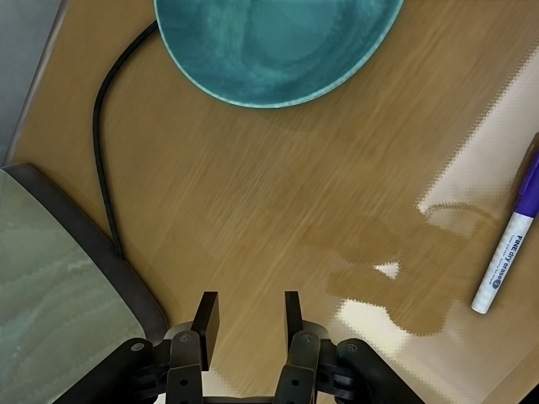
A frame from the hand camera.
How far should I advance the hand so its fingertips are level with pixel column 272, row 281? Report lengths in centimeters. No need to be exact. Measured along the approach axis, the fingertips are short of pixel column 272, row 281 by 10 cm.
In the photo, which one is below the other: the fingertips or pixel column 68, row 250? In the photo, the fingertips are below pixel column 68, row 250.
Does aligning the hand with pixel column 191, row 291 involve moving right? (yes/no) No.
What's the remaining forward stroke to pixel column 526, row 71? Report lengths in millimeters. Projected onto the approach axis, the distance from the fingertips to pixel column 526, row 71 comes to 72 mm.
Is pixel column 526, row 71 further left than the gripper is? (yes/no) No.
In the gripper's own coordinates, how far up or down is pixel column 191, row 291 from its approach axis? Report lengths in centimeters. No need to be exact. The TCP, moving up or down in the gripper's frame to center on pixel column 191, row 291, needs to go 6 cm down.
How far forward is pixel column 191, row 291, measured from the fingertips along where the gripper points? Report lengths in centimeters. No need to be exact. Along the gripper's pointing direction, pixel column 191, row 291 lies ahead of the fingertips by 12 cm.
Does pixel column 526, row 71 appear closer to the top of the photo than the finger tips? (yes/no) Yes.
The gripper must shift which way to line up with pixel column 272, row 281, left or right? To grasp pixel column 272, row 281, the jaws have to slide right.
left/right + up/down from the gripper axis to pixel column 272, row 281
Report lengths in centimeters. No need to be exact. To line the gripper up with pixel column 272, row 281 in its own frame, it should move 1 cm right and 4 cm down.
